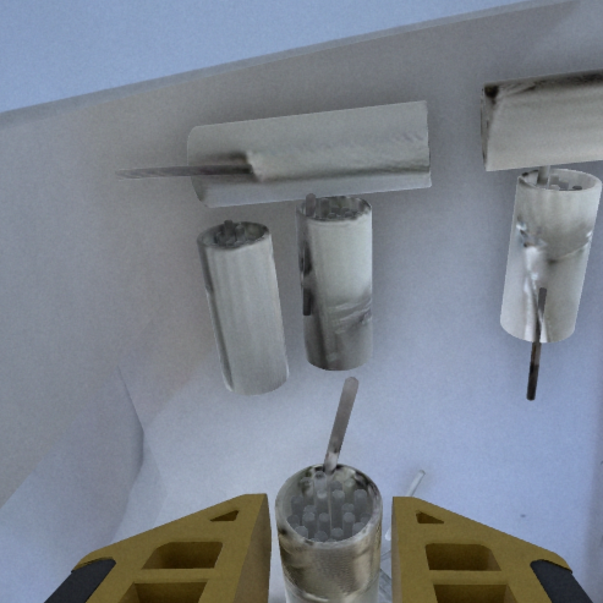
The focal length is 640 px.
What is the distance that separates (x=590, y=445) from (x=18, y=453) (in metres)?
0.172

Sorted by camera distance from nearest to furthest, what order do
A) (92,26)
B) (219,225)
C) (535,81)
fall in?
(92,26), (535,81), (219,225)

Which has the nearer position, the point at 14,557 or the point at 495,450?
the point at 14,557

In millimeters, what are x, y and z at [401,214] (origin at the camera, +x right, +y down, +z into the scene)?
(28, -24, 180)

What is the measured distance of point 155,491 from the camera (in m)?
0.238

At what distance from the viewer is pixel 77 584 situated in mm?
90

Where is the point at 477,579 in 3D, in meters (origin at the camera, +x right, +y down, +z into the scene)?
(0.025, 0.040, 0.087)

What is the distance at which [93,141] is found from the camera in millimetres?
176

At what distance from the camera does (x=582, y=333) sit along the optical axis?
0.613ft

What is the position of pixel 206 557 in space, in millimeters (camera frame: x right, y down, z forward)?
(-16, 42, 104)

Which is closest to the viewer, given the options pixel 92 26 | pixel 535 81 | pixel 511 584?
pixel 92 26

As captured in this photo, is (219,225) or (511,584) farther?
(219,225)

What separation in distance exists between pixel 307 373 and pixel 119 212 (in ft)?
0.248

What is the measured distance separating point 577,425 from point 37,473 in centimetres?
16.4

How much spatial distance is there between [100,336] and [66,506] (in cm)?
5.4

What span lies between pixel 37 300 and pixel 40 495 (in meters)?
0.061

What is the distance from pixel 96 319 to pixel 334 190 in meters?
0.069

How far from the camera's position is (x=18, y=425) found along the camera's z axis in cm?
13.6

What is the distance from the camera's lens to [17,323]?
13.9 cm

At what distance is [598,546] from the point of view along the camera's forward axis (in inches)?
9.15

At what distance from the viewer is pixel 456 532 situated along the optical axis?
0.334ft

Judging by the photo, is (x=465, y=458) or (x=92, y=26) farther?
(x=465, y=458)

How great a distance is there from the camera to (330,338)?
178 mm
